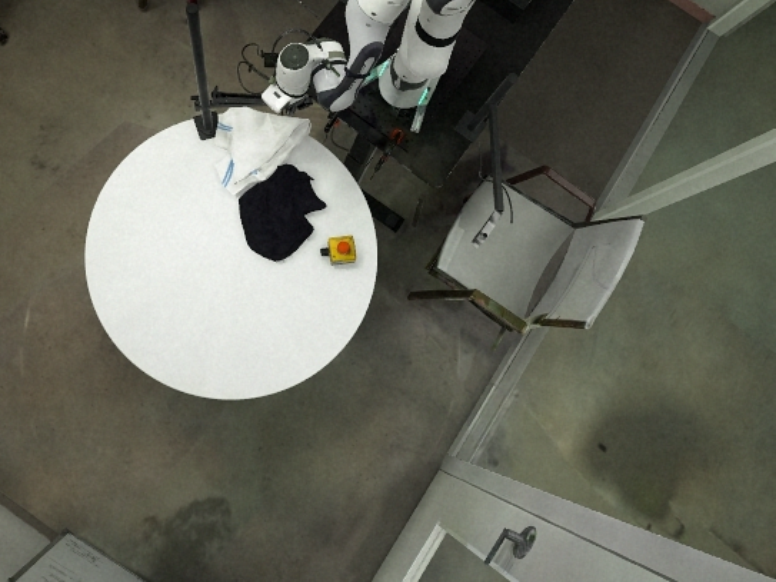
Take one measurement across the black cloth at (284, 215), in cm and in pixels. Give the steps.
Physical size ≈ 23.3 cm
Edges: (254, 185), (307, 238)
Size in the image = sqrt((307 - 254)^2 + (238 - 185)^2) = 75 px
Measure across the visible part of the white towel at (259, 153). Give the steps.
Physical size ≈ 23.3 cm
Edges: (256, 182), (265, 113)
Size in the image = sqrt((265 - 256)^2 + (182 - 113)^2) = 70 px
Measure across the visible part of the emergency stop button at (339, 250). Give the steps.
Physical size ≈ 11.1 cm
Edges: (320, 253), (355, 248)
Size in the image = sqrt((355 - 320)^2 + (253 - 248)^2) = 35 px
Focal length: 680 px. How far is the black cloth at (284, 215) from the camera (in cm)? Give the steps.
Depth = focal length * physical size / size in the image = 680 * 23.3 / 75 = 211.3 cm
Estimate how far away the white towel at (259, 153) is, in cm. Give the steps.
Depth = focal length * physical size / size in the image = 680 * 23.3 / 70 = 226.3 cm
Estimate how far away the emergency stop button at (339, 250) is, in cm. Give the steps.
Depth = focal length * physical size / size in the image = 680 * 11.1 / 35 = 215.7 cm
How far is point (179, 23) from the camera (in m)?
2.99
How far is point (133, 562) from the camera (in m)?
2.54
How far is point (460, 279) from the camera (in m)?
2.46
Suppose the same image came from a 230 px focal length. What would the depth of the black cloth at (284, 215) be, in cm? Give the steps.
Depth = focal length * physical size / size in the image = 230 * 23.3 / 75 = 71.5 cm
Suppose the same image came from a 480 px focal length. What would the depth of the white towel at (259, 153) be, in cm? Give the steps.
Depth = focal length * physical size / size in the image = 480 * 23.3 / 70 = 159.8 cm
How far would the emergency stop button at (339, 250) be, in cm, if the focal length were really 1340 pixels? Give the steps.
Depth = focal length * physical size / size in the image = 1340 * 11.1 / 35 = 425.0 cm
